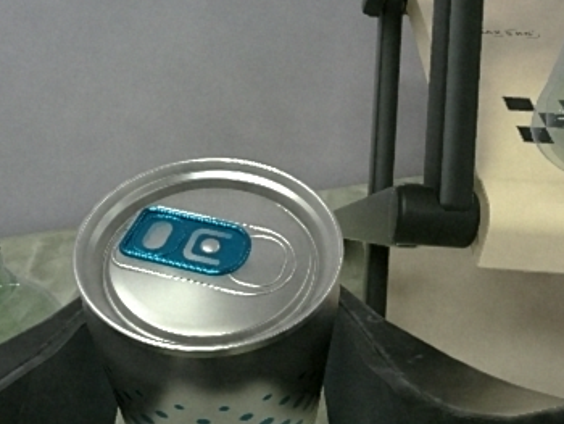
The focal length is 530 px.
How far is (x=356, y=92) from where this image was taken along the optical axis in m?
0.494

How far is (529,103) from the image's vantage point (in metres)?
0.241

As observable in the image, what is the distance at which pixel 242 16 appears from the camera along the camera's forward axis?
16.52 inches

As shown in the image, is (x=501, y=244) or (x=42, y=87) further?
(x=42, y=87)

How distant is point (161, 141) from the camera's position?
0.468m

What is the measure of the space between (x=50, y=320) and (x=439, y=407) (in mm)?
78

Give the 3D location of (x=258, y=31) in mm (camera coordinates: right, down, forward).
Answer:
(-19, -142, 431)

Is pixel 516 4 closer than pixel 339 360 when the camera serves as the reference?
No

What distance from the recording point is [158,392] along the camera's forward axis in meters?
0.092

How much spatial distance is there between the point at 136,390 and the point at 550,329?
384 millimetres

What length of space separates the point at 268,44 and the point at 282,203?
348mm

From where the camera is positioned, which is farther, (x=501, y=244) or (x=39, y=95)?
(x=39, y=95)

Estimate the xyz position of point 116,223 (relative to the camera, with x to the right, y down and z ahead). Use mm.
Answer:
(-35, 3, 111)

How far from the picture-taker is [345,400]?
10.3 centimetres

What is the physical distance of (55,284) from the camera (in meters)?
0.445

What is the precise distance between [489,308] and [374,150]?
0.550 ft

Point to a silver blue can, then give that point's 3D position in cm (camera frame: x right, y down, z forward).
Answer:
(221,357), at (-1.0, 2.4, 8.7)

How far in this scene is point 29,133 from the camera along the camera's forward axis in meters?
0.429
